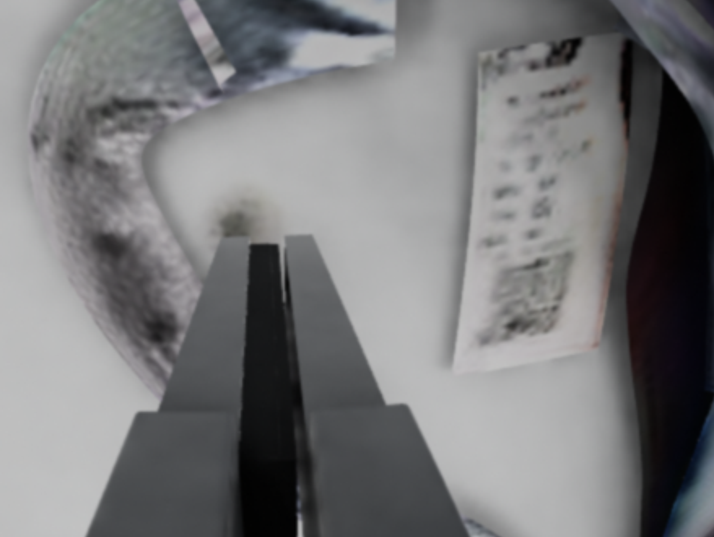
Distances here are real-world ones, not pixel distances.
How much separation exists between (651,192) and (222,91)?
0.08 meters

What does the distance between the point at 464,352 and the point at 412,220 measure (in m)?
0.03

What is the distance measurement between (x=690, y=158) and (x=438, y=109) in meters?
0.05

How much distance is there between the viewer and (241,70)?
86 mm

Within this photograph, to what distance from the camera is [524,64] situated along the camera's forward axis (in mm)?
99

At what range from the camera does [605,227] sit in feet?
0.38

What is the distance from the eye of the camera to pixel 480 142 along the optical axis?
10.4 cm

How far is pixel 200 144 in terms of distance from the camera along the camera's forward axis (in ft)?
0.32

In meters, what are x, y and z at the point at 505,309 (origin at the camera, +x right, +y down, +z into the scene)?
(0.032, 0.009, 0.119)

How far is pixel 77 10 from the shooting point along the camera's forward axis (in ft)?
0.28

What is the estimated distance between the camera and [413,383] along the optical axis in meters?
0.13

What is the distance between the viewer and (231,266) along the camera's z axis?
69 mm

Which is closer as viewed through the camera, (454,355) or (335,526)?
(335,526)

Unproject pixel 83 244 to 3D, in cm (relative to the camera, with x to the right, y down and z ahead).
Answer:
(-5.1, -0.4, 9.7)

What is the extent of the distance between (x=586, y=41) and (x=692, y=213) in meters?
0.04

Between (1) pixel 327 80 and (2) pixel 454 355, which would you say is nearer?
(1) pixel 327 80

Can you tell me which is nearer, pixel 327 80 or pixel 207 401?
pixel 207 401
